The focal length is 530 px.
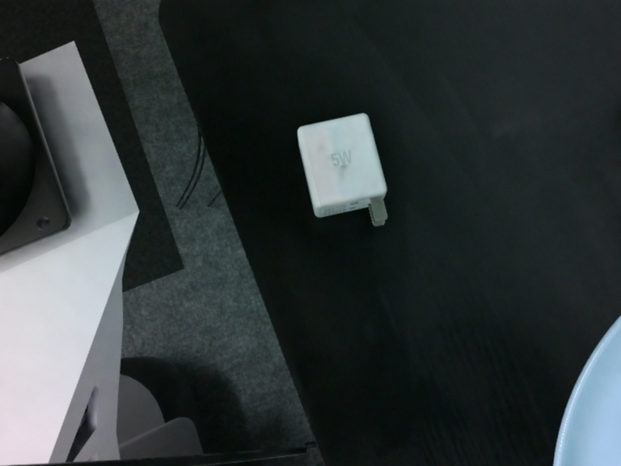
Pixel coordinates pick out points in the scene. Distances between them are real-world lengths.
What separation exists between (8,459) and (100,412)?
0.157 ft

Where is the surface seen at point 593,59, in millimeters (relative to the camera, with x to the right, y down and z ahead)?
(185, -113, 348)

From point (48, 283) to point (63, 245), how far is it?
0.71 inches

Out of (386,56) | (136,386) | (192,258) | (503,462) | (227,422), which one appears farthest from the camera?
(192,258)

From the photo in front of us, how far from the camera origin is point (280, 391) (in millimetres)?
953

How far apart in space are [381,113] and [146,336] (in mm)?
771

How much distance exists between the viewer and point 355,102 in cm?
34.5

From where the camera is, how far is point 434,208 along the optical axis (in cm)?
33.0

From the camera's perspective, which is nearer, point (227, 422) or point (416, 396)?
point (416, 396)

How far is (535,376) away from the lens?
1.012 ft

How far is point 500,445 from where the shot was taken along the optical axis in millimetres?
301

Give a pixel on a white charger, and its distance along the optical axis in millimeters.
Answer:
[344,163], 308 millimeters

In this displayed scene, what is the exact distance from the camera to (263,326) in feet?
3.206

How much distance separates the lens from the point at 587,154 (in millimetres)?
335

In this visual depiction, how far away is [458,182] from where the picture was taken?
33.3cm

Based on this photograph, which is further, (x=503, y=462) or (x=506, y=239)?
(x=506, y=239)

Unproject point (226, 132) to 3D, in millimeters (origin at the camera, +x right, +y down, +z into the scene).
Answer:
(-54, -65, 343)

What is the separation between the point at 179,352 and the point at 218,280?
5.83 inches
